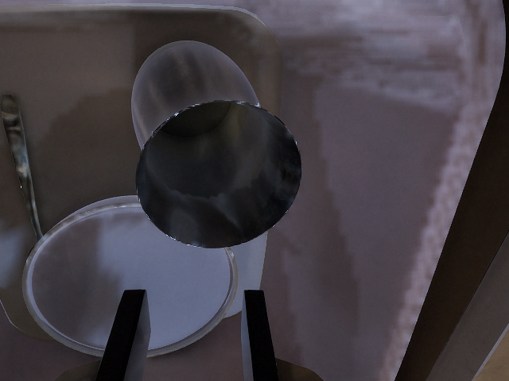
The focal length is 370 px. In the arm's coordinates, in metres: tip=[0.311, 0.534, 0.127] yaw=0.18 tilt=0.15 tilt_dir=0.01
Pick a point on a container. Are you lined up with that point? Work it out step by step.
Container: at (255, 187)
Spot straight below the gripper: (167, 128)
Offset right in the image ~ 0.045 m
Offset up in the image ~ -0.006 m
Image right, in the arm's axes = (cos(yaw), sin(yaw)) = (cos(0.18), sin(0.18)) = (0.984, 0.179)
Image up, in the arm's axes = (-sin(yaw), cos(yaw)) = (-0.179, 0.984)
Move = offset right * image right + offset up * image up = 0.045 * (0.984, 0.179) + (-0.006) * (-0.179, 0.984) = (0.045, 0.002) m
Goal = tip + move = (0.311, 0.534) + (0.045, 0.002) = (0.356, 0.536) m
Length of the move = sqrt(0.045**2 + 0.002**2) = 0.045 m
Lined up (within 0.02 m)? 0.045 >= 0.02, so no
